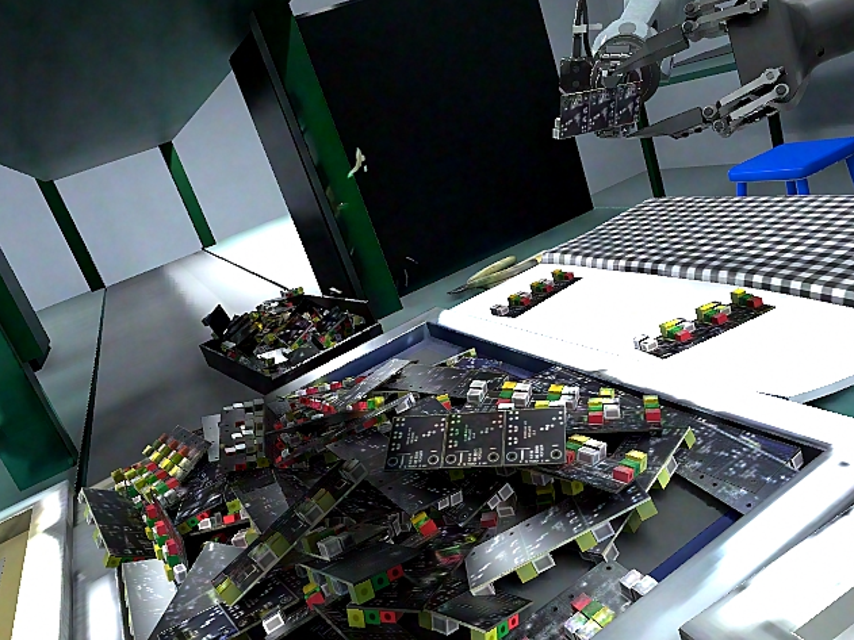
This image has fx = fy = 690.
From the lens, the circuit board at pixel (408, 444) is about 42 cm away.
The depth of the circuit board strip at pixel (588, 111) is 64 cm.
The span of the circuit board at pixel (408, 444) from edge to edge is 4 cm.
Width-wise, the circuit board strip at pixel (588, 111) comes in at 4 cm.
